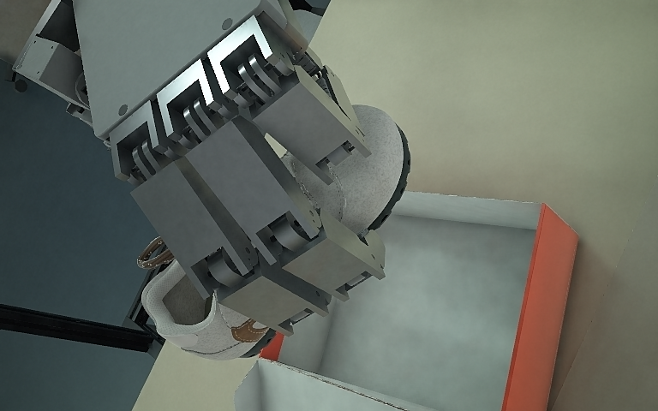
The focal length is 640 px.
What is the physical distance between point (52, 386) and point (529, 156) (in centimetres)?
190.7

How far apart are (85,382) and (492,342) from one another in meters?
1.720

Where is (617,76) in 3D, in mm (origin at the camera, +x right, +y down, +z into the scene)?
(228, -102, 508)

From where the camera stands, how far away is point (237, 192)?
256 millimetres

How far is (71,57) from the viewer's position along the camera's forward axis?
310mm

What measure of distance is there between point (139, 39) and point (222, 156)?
75 millimetres

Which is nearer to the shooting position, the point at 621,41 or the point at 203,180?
the point at 203,180

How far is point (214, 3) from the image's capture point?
0.862 ft

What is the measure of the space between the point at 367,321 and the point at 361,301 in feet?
0.064

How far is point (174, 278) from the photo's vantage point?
1.187ft

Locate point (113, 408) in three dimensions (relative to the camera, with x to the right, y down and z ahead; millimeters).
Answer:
(-611, 575, 1817)

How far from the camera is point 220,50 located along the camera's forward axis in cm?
25.2

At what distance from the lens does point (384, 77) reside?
64.8cm

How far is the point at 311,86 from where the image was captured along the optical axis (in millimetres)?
260

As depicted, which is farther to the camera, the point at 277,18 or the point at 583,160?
the point at 583,160

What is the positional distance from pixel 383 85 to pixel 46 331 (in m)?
1.074

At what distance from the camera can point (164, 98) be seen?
261mm

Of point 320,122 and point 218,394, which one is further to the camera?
point 218,394

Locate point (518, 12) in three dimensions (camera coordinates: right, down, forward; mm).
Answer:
(171, -175, 579)

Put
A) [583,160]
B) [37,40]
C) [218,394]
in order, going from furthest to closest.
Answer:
[218,394] > [583,160] > [37,40]

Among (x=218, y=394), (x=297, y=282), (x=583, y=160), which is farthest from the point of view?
(x=218, y=394)

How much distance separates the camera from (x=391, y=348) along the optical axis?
547 millimetres

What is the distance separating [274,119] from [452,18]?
1.372 ft
